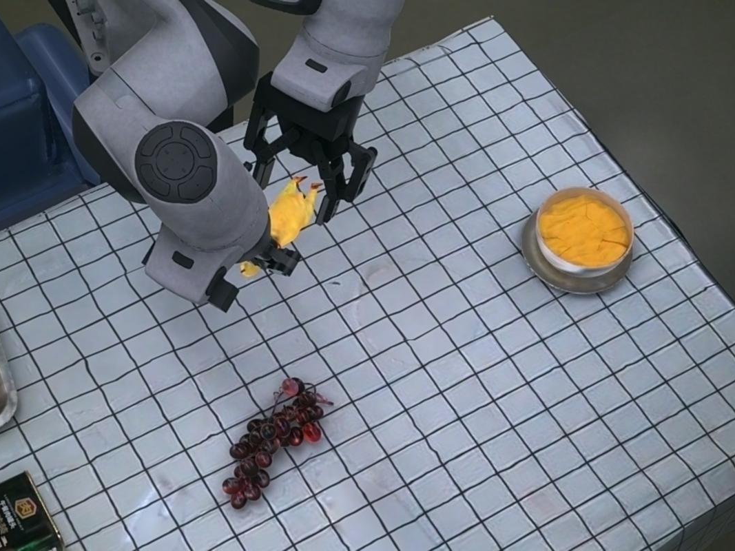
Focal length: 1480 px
The spot at pixel (x=264, y=219) — depth (metres)? Answer in a sentence.
=> Relative to the camera, the spot at pixel (x=264, y=219) sits at a depth of 1.38 m.
What's the depth of the bowl near (x=563, y=265) in this frame (metres)? Answer in a sentence.
=> The camera sees the bowl near (x=563, y=265) at a depth of 1.70 m.
I wonder if the spot at pixel (x=76, y=96) is further away from the camera than the yellow rubber chicken near (x=291, y=205). Write 1 for yes and 0 for no.
=> 1
Please compare the spot at pixel (x=258, y=87) and the spot at pixel (x=153, y=121) and say which is nearer to the camera. Answer in a sentence.
=> Between the spot at pixel (x=258, y=87) and the spot at pixel (x=153, y=121), the lens is nearest to the spot at pixel (x=153, y=121).
Give an estimate of the distance between the bowl near (x=563, y=265) and the spot at pixel (x=220, y=304). Report lengths in metres. Answer in a sentence.
=> The segment joining the bowl near (x=563, y=265) and the spot at pixel (x=220, y=304) has a length of 0.49 m.
how far away is the spot at pixel (x=310, y=91) from the camera in this shot
Report lengths in metres. Answer in a sentence.
=> From the lens, the spot at pixel (x=310, y=91) is about 1.40 m away.
